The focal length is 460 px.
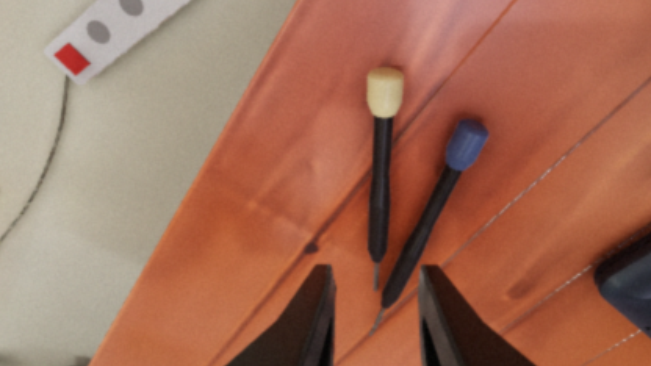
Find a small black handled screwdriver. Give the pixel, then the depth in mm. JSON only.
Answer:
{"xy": [473, 139], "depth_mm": 165}

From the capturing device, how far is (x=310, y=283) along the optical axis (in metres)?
0.113

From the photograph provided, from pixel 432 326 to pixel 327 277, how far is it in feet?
0.097

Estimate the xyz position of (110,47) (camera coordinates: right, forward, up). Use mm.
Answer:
(-266, 617, 168)

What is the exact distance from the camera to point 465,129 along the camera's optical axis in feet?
0.543

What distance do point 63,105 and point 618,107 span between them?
0.718 metres

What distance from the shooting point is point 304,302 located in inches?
4.03

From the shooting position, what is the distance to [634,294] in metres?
0.190

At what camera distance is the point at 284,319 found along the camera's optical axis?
0.095 m

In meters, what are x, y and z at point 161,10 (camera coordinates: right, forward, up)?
(-0.192, 0.584, 0.205)

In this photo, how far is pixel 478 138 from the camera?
0.541 feet

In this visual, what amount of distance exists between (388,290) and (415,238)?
3.4cm

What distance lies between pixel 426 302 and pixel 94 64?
637mm

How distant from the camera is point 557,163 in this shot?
0.178 meters

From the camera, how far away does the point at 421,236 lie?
0.641 ft
